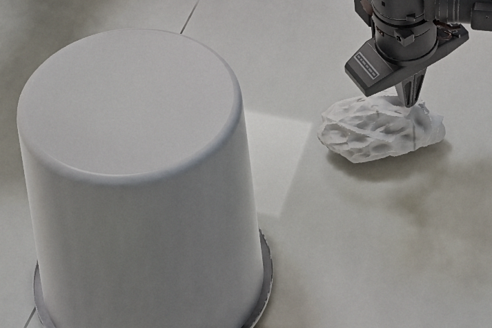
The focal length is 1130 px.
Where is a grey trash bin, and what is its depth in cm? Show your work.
Location: (171, 238)
Opposite edges: (27, 193), (251, 172)
Span in the image = sqrt((251 - 27)^2 + (193 - 172)^2) = 225 px
True span ≈ 18.7 cm
Distance = focal length * true span / span in the image = 1130 * 18.7 / 225 = 93.9 cm
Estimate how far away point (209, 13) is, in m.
1.378
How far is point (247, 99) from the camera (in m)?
1.270
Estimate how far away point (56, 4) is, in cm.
139.2
